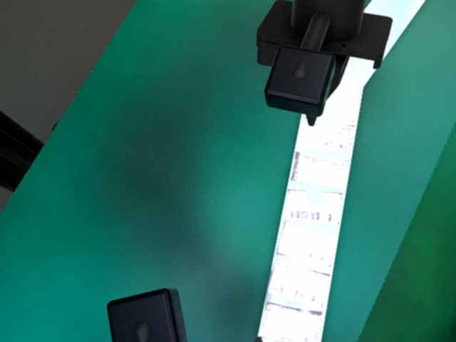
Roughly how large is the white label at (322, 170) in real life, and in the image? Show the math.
Physical size ~ 5.9 cm
Opposite edges: (293, 165), (348, 175)
Size in pixels = sqrt((348 - 293)**2 + (175 - 165)**2) = 56 px
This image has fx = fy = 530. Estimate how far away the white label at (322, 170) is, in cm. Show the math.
Distance = focal length * physical size / size in pixels = 530 * 5.9 / 56 = 55.8 cm
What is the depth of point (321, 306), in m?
0.531
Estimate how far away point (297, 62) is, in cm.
37.1
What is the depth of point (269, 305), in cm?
53.9
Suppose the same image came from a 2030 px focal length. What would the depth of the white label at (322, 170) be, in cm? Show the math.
Distance = focal length * physical size / size in pixels = 2030 * 5.9 / 56 = 213.9 cm
